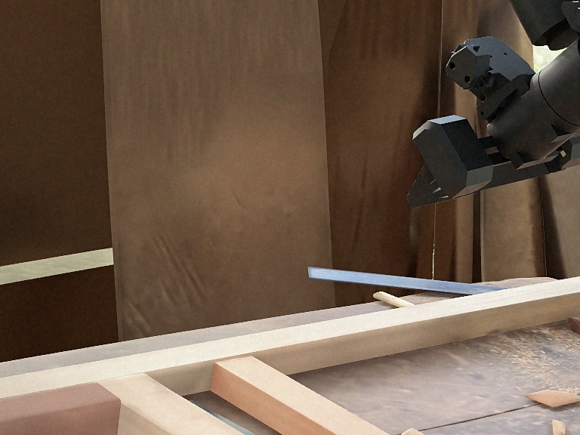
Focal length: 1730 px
> Work out how far the orange chip at <545, 399> is from the camera's viewpoint. Answer in a sentence.
The camera depth at the orange chip at <545, 399> is 1.71 m.
> the depth at the spot at pixel <161, 370>? Answer in a sentence.
The distance between the lens and the spot at pixel <161, 370> is 1.57 m.
> How far does the spot at pixel <190, 176> lie from the point of view of this shot? Answer in a sentence.
In this image, the depth of the spot at pixel <190, 176> is roughly 2.66 m.
> Which one is closer up, the spot at pixel <272, 408> or the spot at pixel <254, 251>? Answer in a sentence.
Of the spot at pixel <272, 408> and the spot at pixel <254, 251>, the lower depth value goes to the spot at pixel <272, 408>.
> Which would the camera see as farther away: the spot at pixel <464, 302> or the spot at pixel <257, 47>? Answer in a sentence.
Of the spot at pixel <464, 302> and the spot at pixel <257, 47>, the one farther from the camera is the spot at pixel <257, 47>.
> Give an estimate of the distance between the spot at pixel <268, 174> and the orange chip at <545, 399>. Answer in a sentence.
The distance from the spot at pixel <268, 174> to the orange chip at <545, 399> is 1.10 m.
> How far is the spot at pixel <268, 174> from me, looking through this camera? Answer in a sentence.
The image puts the spot at pixel <268, 174> at a depth of 2.74 m.
